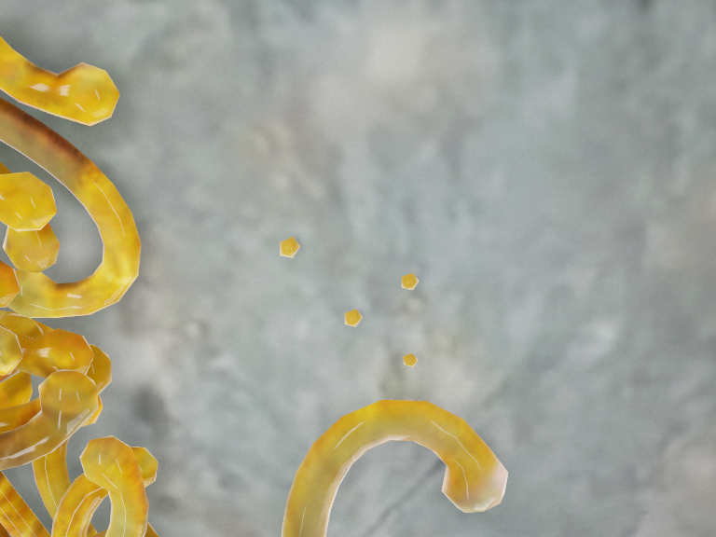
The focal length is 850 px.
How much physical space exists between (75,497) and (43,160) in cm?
5.2

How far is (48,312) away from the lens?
123 mm

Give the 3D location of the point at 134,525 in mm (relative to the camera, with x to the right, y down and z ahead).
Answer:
(-32, 37, 122)

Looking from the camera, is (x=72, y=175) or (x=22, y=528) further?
(x=22, y=528)

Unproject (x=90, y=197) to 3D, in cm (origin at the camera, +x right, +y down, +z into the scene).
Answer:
(-3.7, -1.0, 11.6)

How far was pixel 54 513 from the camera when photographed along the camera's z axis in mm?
135

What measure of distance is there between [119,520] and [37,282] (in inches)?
1.42

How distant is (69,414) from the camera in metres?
0.11

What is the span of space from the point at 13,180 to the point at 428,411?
0.06 m

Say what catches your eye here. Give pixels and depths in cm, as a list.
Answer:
- curly yellow-orange strands (111,465): 11.7 cm

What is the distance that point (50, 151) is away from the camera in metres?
0.11

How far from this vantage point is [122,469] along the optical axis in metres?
0.12

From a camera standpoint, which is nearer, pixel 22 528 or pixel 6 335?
pixel 6 335

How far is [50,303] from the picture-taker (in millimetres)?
122

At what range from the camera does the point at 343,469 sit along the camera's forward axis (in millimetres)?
97

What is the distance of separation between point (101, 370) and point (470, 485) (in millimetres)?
53

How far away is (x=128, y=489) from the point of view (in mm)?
120
